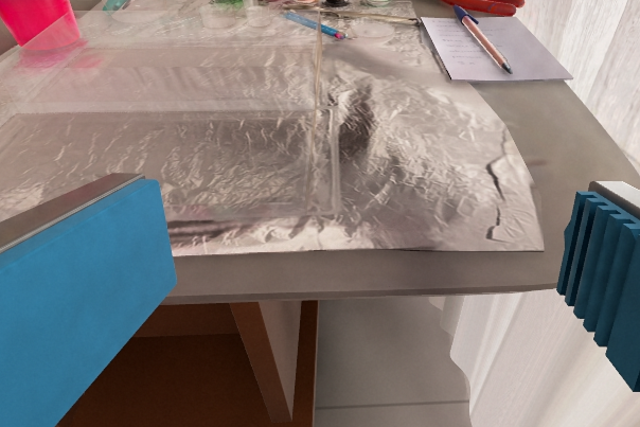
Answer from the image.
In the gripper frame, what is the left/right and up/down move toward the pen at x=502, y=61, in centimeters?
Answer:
It's 9.9 centimetres to the right and 2.5 centimetres up.
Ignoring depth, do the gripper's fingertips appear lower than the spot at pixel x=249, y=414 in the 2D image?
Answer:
No.
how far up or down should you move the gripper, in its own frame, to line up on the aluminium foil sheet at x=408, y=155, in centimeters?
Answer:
You'd move 2.4 centimetres down.
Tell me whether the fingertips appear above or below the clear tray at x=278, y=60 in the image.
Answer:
In the image, the fingertips are below the clear tray at x=278, y=60.
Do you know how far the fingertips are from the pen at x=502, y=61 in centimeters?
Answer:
My estimate: 30.8 centimetres.
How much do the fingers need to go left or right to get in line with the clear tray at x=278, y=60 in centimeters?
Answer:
Best guess: 7.5 centimetres to the left.
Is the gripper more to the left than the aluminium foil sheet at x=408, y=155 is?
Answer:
yes
